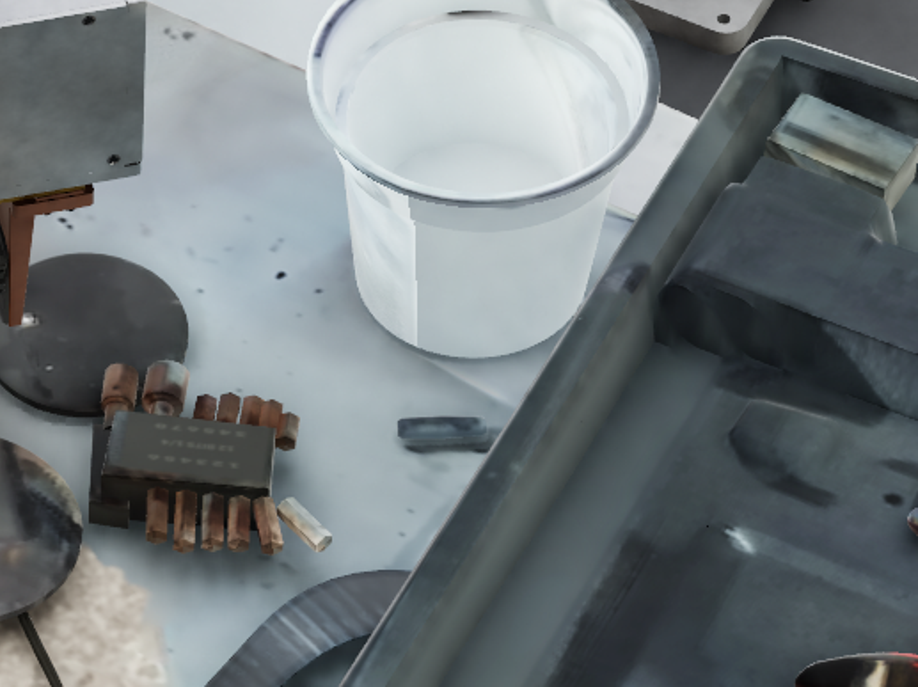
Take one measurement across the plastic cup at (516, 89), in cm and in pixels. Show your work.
Real size: about 12.1 cm
Edges: (307, 89), (660, 89)
Apparent size = 660 - 307 = 353 px
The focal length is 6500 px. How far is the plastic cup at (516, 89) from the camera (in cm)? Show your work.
Distance from the camera = focal length * real size / apparent size = 6500 * 12.1 / 353 = 222.8 cm
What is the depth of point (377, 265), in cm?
226.1
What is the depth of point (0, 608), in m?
2.19
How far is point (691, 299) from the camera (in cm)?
219.9
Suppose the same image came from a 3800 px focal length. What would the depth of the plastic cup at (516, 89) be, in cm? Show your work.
Distance from the camera = focal length * real size / apparent size = 3800 * 12.1 / 353 = 130.3 cm
